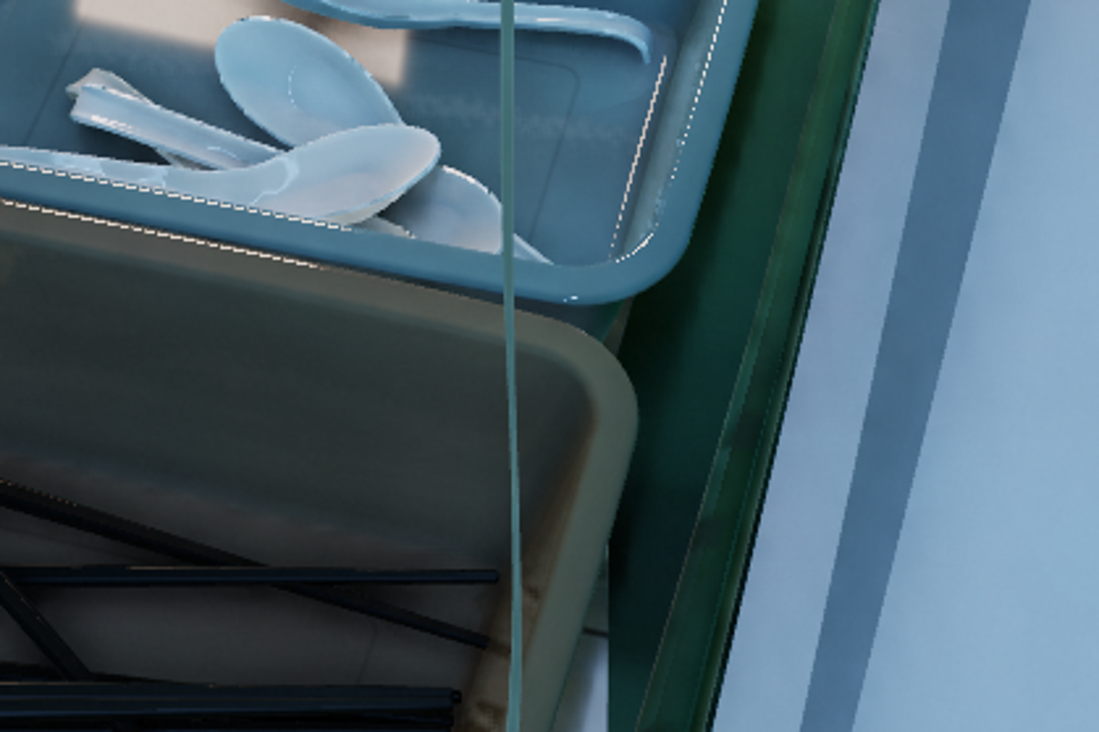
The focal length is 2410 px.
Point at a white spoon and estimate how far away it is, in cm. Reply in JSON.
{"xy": [287, 61], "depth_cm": 84.7}
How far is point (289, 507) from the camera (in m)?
0.755
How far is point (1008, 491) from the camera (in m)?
0.797
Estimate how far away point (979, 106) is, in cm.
38.9
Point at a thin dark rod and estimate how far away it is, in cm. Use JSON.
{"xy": [302, 728], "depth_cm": 70.7}
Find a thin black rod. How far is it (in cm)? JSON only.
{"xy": [93, 518], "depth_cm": 73.6}
